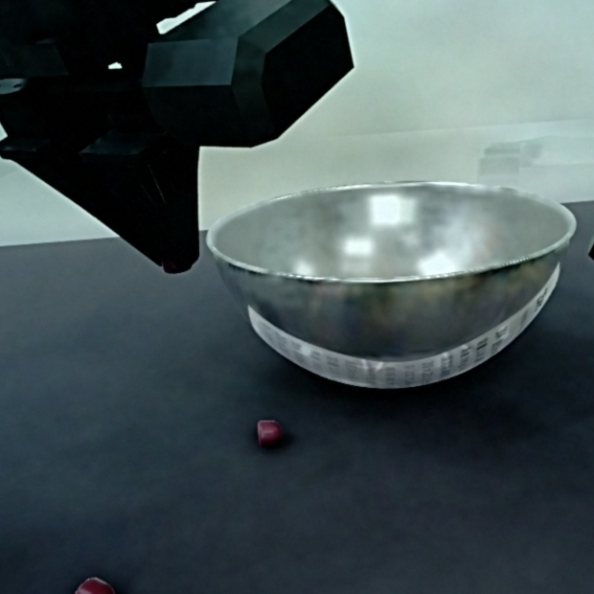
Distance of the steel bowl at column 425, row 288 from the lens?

About 29 centimeters

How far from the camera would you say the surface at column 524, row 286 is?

About 31 centimeters

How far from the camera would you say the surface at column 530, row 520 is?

About 27 centimeters

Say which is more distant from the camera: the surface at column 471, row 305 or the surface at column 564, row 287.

The surface at column 564, row 287

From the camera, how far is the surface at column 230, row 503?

About 30 centimeters

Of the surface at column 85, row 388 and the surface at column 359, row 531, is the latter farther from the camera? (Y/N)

N

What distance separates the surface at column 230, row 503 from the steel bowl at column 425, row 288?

About 13 centimeters

